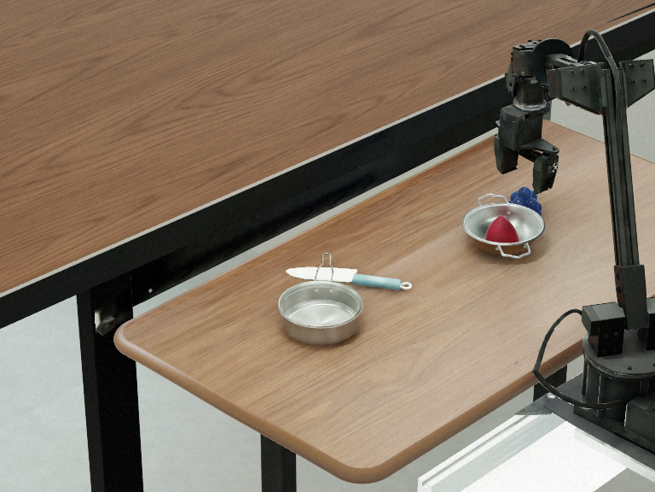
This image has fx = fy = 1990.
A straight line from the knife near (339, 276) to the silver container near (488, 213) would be 0.7 ft long.
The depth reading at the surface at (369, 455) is 6.7 ft.
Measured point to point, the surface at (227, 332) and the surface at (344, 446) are 0.8 ft apart.
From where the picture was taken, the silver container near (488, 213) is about 8.0 ft away.
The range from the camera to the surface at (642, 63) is 6.8 ft.
